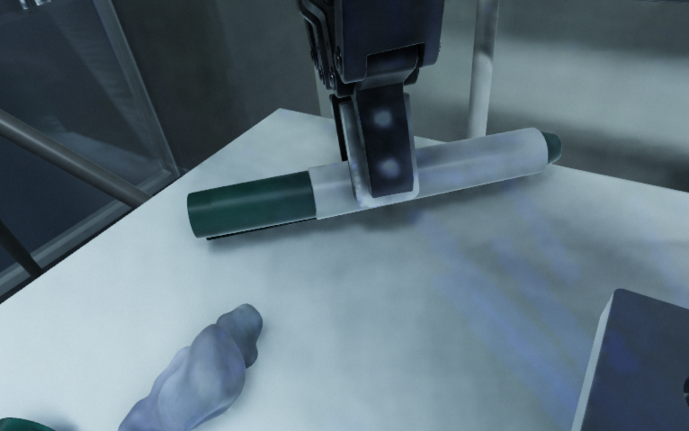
- With the spot at (639,279) as zero, what's the depth of the spot at (165,31)?
- Around 95.2 cm deeper.
- Camera-to-green capped white marker at (498,148) range?
- The depth is 16.8 cm.
- What is the depth value of the spot at (594,312)?
- 13.5 cm or so.
- Say the depth of the spot at (455,222).
- Roughly 17.2 cm from the viewpoint.
- Determine the additional camera distance of the spot at (545,111) over the spot at (246,309).
- Something like 85.2 cm.
- camera to the spot at (141,1) distance pls
- Its depth is about 108.2 cm.
- In three-dimensional space, how far apart are the green capped white marker at (498,148) and the spot at (165,31)?
- It comes to 112.4 cm.
